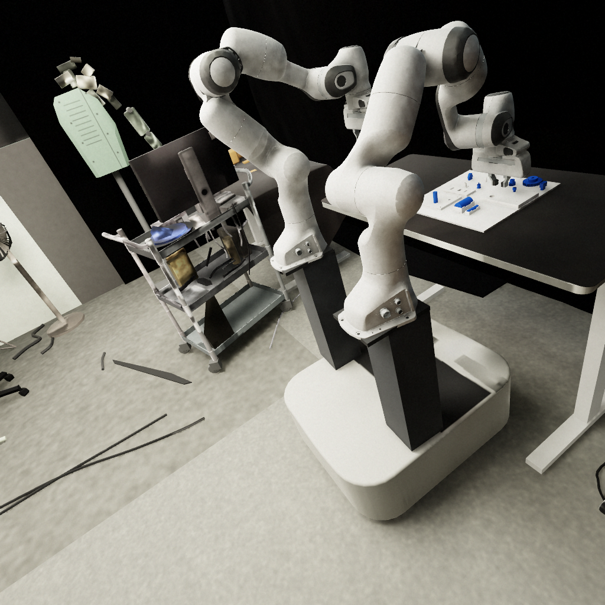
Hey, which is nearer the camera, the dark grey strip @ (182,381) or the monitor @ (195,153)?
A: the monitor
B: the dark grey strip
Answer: A
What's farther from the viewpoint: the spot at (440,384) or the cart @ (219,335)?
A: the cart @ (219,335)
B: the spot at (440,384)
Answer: A
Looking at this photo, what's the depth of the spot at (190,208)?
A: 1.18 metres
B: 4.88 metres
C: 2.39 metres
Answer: C
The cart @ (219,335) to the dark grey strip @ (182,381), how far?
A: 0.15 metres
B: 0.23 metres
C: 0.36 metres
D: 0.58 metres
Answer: C
